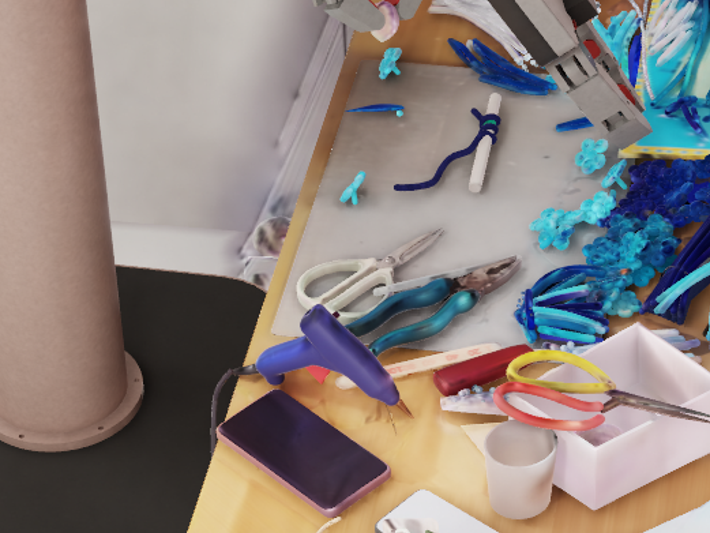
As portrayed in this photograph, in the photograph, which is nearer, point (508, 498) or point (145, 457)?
point (508, 498)

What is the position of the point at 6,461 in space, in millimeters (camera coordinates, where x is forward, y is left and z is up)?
(3280, 387, -216)

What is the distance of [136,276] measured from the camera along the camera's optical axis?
11.594ft

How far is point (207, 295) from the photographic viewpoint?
350.0 cm

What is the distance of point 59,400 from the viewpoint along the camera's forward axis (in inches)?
128.60

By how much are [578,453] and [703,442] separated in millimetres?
127

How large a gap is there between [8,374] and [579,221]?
0.78 meters

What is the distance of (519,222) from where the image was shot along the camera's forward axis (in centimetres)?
280.8

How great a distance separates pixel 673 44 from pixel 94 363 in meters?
0.74

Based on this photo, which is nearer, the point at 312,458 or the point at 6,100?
the point at 312,458

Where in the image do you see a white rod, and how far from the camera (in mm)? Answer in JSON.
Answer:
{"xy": [476, 171], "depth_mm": 2852}

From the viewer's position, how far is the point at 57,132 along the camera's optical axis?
305.8 centimetres

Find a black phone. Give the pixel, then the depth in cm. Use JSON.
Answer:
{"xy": [265, 428], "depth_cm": 256.7}

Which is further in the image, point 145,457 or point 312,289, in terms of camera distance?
point 145,457

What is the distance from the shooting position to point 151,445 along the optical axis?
3293mm

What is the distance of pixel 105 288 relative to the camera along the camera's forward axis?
3224mm

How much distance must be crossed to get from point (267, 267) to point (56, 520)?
787 mm

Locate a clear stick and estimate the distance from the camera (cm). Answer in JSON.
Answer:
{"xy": [483, 265], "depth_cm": 274.4}

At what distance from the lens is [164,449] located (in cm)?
328.6

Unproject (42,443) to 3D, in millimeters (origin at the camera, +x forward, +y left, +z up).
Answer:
(3283, 347, -197)
